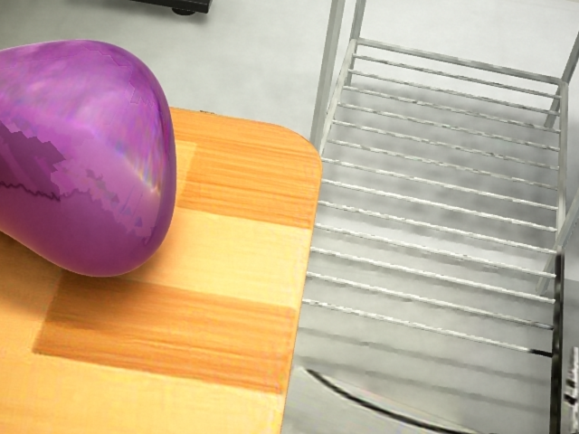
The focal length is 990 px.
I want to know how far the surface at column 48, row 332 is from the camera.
I'd say 256 mm.
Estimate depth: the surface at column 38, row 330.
Estimated at 256 mm.
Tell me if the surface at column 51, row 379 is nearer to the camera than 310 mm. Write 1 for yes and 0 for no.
1
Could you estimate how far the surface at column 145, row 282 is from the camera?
271 mm, roughly.
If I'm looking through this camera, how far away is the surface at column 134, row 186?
Roughly 248 mm.
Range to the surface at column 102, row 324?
Around 260 mm.
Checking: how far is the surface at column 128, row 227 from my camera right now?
It's 250 mm away.
